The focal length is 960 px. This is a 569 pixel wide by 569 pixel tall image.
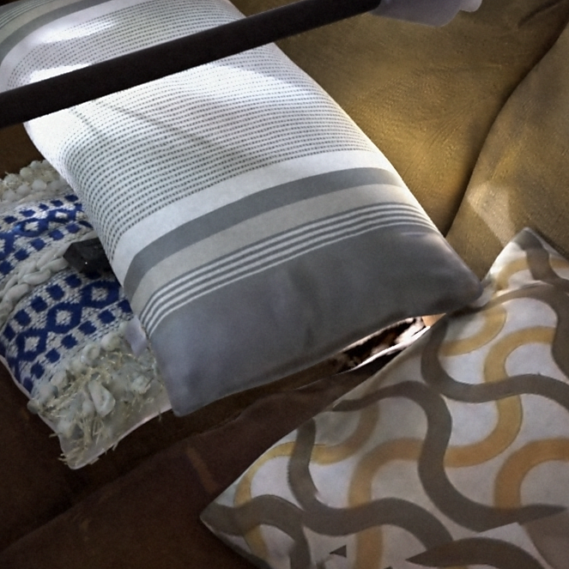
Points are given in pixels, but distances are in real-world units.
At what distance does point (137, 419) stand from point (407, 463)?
0.264 m

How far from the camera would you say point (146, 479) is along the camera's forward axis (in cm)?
97.4

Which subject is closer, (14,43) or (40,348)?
(40,348)

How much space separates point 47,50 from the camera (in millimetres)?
1064

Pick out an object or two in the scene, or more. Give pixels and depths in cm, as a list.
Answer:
- striped pillow (269, 174): 94.2 cm

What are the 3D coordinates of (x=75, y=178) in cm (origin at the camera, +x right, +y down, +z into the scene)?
(-21.1, -10.7, 96.7)

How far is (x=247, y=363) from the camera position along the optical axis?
33.90 inches

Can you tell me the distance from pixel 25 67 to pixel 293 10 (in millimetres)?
737

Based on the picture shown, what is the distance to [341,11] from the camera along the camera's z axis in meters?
0.410

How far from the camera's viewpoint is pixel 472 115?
3.555ft

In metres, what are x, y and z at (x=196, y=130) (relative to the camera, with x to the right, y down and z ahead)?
(-0.089, -0.155, 0.969)

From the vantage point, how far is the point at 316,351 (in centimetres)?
89.6

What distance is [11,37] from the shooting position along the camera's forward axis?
1100mm

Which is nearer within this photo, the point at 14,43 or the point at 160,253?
the point at 160,253

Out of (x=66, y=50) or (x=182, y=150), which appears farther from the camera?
(x=66, y=50)

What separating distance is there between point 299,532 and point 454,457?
0.495ft

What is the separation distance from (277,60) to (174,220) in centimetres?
27.6

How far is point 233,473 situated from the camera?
98.3 centimetres
